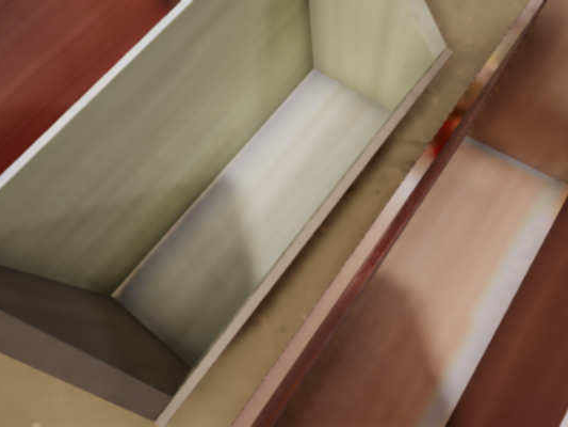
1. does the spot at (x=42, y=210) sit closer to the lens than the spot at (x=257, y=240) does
Yes.
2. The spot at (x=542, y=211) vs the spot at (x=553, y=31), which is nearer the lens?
The spot at (x=553, y=31).
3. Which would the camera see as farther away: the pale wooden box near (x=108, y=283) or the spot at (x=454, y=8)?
The spot at (x=454, y=8).
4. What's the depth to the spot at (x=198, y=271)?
122 millimeters.
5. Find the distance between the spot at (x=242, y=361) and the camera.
113 millimeters.
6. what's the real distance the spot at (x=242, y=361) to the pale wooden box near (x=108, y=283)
48 millimeters.
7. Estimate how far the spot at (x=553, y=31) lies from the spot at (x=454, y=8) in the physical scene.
82 millimeters.
